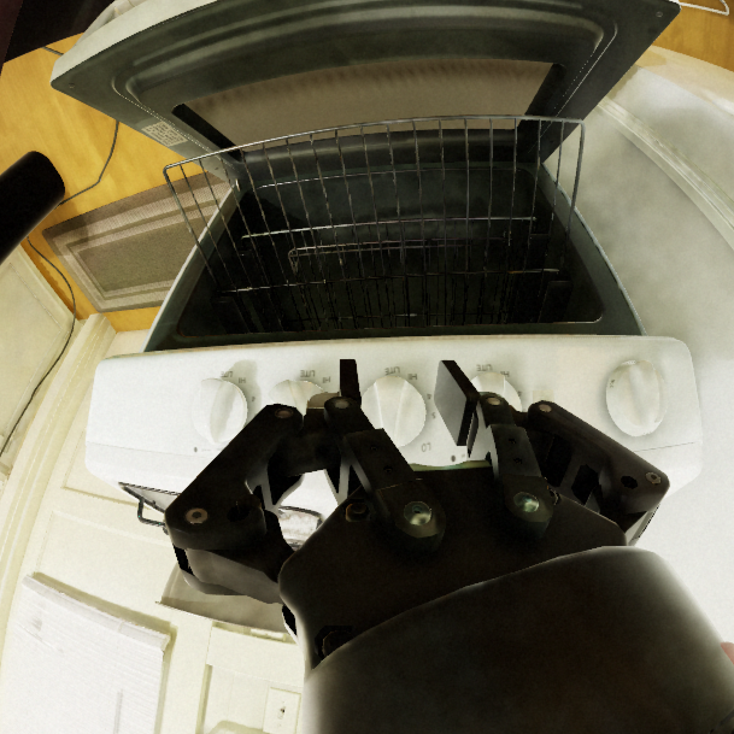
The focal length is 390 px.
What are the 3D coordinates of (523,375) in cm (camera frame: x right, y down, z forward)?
(12.3, 0.7, 28.6)

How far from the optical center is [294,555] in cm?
7.2

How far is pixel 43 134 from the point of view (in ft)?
2.532

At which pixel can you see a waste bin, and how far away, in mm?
(4,203), 710 mm

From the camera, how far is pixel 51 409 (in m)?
1.160

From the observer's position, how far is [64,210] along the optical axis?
3.355 feet

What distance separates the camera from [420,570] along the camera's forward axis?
2.73 inches

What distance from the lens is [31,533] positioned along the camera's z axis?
96.8cm

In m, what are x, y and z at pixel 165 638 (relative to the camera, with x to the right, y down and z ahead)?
(-0.508, 0.725, 0.743)

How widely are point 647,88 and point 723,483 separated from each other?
0.437m

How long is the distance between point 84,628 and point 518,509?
132.4 cm

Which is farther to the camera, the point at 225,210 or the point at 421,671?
the point at 225,210

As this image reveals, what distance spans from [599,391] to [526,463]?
23.4 cm

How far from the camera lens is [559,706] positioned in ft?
0.080

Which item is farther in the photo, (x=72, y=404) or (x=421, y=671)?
(x=72, y=404)

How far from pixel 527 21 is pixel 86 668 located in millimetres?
1577

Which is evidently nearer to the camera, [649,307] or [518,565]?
[518,565]

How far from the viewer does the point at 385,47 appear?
26.4 cm
